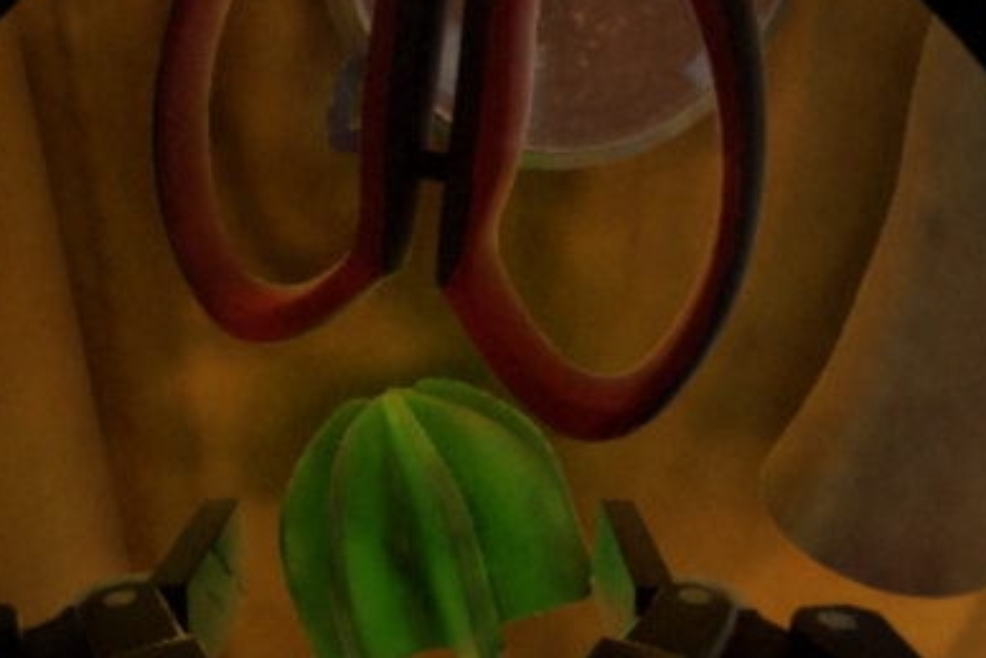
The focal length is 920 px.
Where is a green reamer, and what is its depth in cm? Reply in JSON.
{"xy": [374, 567], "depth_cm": 16.3}
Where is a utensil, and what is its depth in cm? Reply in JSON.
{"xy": [181, 176], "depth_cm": 14.5}
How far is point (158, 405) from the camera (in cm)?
19.7
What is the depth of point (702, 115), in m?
0.157
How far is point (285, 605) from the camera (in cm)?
23.0
